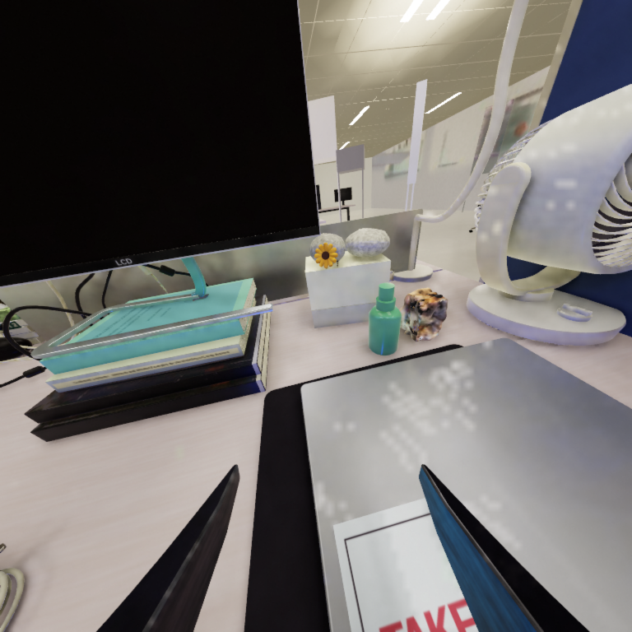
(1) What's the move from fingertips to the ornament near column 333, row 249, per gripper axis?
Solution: 2.1 cm right, 10.7 cm up, 24.1 cm forward
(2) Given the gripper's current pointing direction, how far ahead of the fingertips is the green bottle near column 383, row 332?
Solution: 19.6 cm
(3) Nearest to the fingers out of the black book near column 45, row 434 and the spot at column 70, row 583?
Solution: The spot at column 70, row 583
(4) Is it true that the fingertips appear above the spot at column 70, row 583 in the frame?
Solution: Yep
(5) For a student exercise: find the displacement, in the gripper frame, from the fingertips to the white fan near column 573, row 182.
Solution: 26.6 cm right, 17.4 cm up, 17.2 cm forward
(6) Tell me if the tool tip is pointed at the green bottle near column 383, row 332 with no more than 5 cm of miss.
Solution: Nope
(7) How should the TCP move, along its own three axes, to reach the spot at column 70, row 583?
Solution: 19.6 cm left, 14.0 cm down, 1.2 cm forward
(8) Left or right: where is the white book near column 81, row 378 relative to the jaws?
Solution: Left
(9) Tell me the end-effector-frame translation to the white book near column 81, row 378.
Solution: 32.1 cm left, 5.8 cm down, 15.3 cm forward
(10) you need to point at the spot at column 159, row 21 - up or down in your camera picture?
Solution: Up
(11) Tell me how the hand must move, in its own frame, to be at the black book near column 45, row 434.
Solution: 35.5 cm left, 12.0 cm down, 12.2 cm forward
